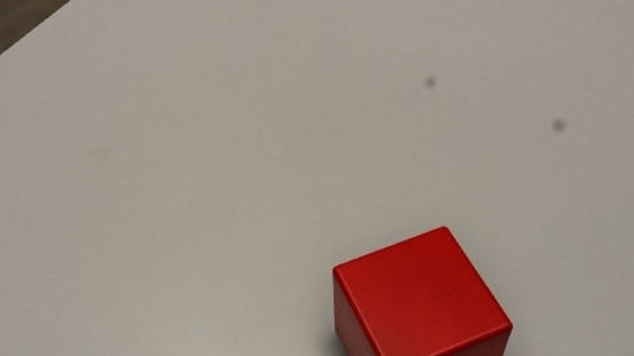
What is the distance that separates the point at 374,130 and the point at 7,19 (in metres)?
1.505

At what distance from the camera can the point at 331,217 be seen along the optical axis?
0.959ft

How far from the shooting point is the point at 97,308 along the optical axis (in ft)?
0.882

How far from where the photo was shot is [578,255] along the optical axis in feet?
0.909

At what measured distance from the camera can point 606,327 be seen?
0.258 metres

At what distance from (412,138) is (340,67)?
0.055m

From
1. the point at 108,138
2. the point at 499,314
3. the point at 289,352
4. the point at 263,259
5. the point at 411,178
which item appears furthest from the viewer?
the point at 108,138

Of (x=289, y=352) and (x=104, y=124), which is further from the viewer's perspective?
(x=104, y=124)

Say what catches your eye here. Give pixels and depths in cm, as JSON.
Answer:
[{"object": "red cube", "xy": [404, 298], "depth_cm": 22.1}]

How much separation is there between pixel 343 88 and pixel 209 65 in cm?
6.6

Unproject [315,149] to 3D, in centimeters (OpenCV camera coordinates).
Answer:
(-0.1, -1.2, 31.6)

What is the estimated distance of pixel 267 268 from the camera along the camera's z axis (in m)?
0.278

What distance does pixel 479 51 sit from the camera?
0.352 m

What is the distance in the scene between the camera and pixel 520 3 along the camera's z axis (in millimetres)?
374

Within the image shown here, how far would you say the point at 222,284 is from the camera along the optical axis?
274 millimetres

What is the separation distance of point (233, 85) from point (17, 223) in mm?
113

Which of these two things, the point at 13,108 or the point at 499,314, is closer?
the point at 499,314

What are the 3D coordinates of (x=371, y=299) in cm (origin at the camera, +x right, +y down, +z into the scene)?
(1.6, 3.6, 22.1)
